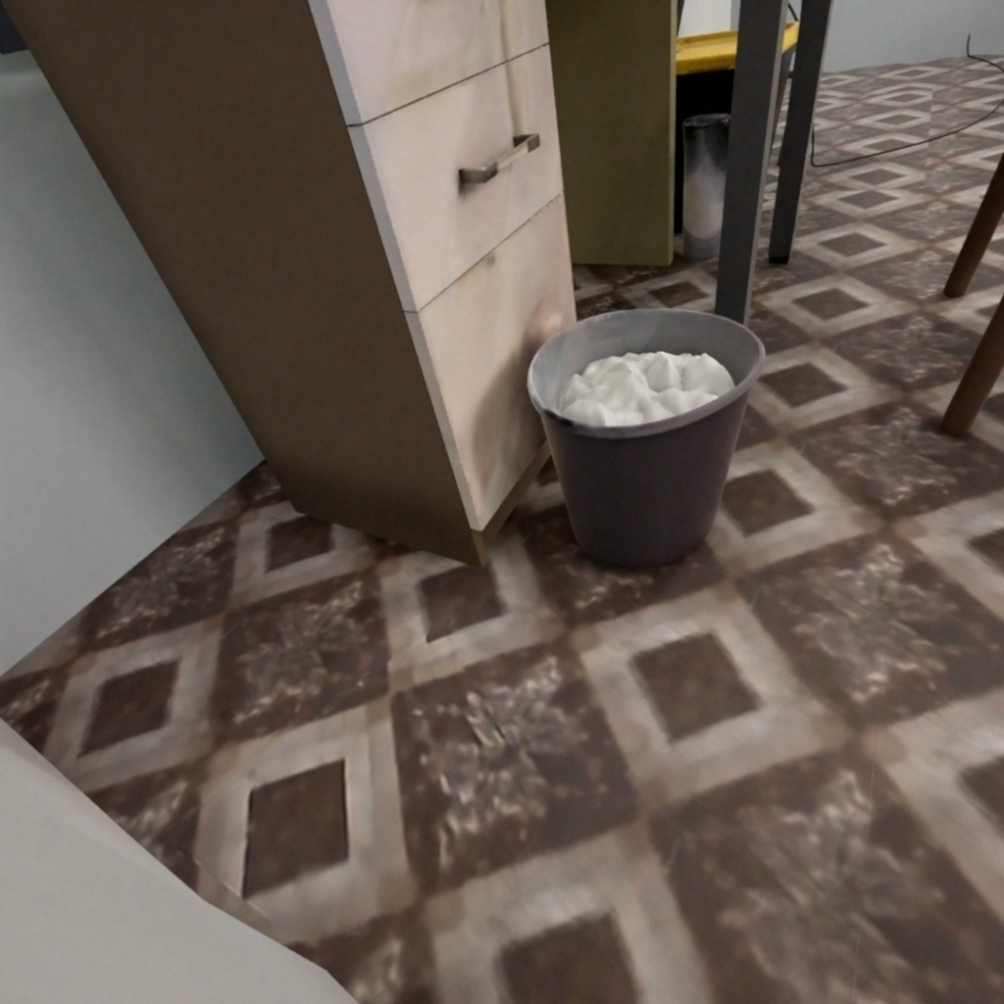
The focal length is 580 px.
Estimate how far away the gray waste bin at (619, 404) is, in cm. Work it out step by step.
Actual size ≈ 29.3 cm
Edges: (587, 554), (664, 308)
Apparent size = √((664 - 587)² + (554 - 308)²) = 258 px
Distance from the camera = focal length · actual size / apparent size = 580 · 29.3 / 258 = 65.9 cm
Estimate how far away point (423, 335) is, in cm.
50.0
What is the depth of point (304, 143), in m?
0.43
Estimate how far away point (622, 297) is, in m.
1.20
